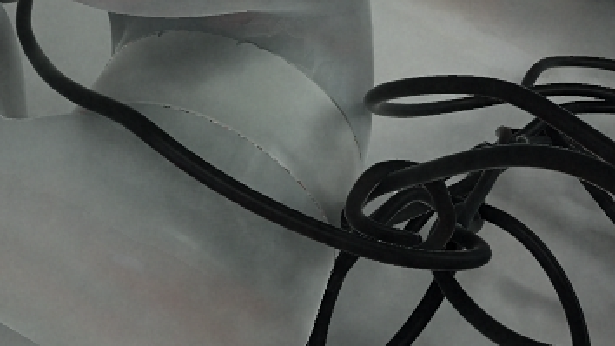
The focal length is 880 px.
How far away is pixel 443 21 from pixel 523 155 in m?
0.20

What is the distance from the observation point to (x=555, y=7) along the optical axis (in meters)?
0.35

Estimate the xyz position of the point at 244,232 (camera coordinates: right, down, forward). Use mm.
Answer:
(-12, 11, 169)

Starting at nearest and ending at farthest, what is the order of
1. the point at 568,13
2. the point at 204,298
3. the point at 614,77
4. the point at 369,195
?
the point at 204,298, the point at 369,195, the point at 614,77, the point at 568,13

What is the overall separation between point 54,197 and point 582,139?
3.91 inches

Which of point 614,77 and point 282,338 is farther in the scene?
point 614,77

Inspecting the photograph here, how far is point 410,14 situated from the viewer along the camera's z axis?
1.109 feet

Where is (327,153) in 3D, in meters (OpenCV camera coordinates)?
(0.004, -0.004, 0.198)

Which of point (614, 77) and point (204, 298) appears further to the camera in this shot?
point (614, 77)

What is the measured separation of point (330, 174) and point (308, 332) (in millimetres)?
35

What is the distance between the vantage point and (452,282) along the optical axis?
188 mm

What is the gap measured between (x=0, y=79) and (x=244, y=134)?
0.06 meters

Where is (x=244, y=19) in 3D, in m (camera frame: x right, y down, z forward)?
(-0.015, -0.035, 0.200)

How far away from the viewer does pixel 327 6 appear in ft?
0.63

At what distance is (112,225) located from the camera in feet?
0.54

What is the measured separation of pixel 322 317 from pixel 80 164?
0.07 metres

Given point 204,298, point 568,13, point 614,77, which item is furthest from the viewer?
point 568,13

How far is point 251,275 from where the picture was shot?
16.9cm

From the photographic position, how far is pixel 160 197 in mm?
165

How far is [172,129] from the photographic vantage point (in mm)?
177

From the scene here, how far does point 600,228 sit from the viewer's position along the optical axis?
0.27 metres

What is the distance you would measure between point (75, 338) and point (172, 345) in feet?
0.09

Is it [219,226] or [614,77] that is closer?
[219,226]
